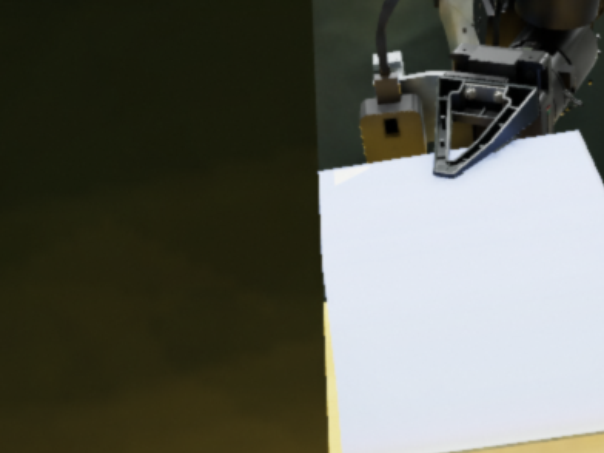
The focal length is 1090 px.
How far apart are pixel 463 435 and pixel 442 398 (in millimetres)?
25

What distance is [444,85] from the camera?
2.270ft

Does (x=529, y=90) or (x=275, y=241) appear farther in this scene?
(x=529, y=90)

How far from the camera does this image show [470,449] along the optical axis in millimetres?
465

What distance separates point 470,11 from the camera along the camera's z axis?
3.354 feet

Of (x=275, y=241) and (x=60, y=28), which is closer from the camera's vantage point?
(x=60, y=28)

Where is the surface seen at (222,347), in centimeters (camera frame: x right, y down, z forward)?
(-2.1, 3.2, 28.7)

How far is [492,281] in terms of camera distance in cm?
55.4

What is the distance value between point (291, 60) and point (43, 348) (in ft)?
0.311

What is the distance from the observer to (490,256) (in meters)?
0.571

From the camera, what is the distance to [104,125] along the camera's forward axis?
263 millimetres

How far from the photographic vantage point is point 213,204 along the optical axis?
10.82 inches

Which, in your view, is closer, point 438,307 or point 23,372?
point 23,372

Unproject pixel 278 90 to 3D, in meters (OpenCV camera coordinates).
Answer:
(-0.006, -0.034, 0.271)

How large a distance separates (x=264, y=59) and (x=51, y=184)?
0.195ft

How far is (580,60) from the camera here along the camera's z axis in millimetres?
745

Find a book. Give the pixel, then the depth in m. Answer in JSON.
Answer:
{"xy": [496, 278], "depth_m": 0.555}

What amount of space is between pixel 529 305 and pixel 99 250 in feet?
1.017
